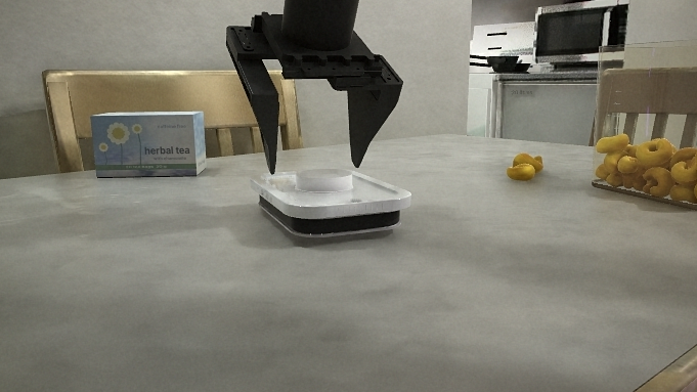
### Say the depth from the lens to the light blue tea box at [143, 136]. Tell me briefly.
Looks like 70.9 centimetres.

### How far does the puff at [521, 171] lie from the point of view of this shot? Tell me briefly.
67.1 centimetres from the camera.

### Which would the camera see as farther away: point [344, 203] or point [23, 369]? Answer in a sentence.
It's point [344, 203].

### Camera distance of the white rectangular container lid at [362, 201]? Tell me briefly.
Approximately 42.4 centimetres.

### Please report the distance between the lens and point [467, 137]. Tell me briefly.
Somewhere near 116.4 centimetres.

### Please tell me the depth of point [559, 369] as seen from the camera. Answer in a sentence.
It's roughly 24.1 centimetres from the lens.

